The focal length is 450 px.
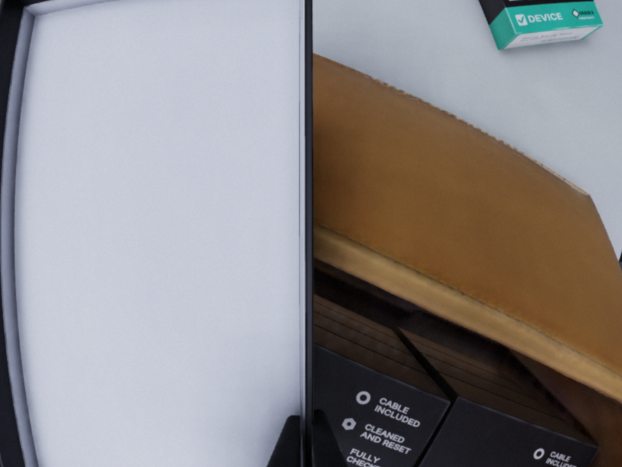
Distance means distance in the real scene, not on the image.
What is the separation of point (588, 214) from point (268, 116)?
0.274 meters

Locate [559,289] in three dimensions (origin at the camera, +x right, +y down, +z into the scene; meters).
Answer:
(0.125, 0.027, 0.203)

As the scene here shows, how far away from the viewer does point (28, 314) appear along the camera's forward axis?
124mm

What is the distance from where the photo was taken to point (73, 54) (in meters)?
0.125

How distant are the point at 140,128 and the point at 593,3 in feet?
1.373

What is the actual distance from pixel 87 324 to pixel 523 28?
379mm

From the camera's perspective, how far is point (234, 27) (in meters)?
0.125

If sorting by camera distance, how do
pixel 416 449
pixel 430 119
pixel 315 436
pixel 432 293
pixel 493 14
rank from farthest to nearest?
pixel 493 14 > pixel 430 119 > pixel 416 449 > pixel 432 293 > pixel 315 436

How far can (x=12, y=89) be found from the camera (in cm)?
11.9

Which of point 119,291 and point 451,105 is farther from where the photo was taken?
point 451,105

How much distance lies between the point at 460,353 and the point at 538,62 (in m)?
0.278

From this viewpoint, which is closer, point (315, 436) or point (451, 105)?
point (315, 436)

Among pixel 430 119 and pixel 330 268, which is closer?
pixel 430 119

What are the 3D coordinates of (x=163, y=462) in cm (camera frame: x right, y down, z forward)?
(-4.6, 7.1, 12.3)

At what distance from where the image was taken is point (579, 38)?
36.4cm

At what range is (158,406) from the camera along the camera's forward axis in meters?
0.124

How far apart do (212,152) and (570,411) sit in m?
0.270

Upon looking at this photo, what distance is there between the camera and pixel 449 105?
0.368m

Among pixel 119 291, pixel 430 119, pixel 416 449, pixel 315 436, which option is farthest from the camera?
pixel 430 119

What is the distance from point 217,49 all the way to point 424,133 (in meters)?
0.179

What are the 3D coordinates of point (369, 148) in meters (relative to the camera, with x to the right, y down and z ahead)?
(0.030, -0.044, 0.232)

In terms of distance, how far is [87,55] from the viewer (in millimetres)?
125

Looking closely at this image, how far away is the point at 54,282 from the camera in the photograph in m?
0.124
